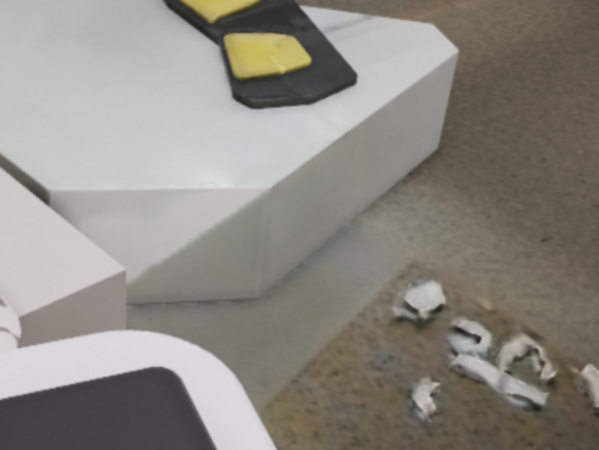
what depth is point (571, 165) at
I'd say 1.70 metres.
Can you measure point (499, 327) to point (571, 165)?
0.44 metres or so.
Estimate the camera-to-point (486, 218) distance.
Looks like 1.56 metres.
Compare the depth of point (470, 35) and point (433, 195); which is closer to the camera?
Point (433, 195) is nearer the lens.
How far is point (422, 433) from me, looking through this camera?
1.20 metres, roughly.
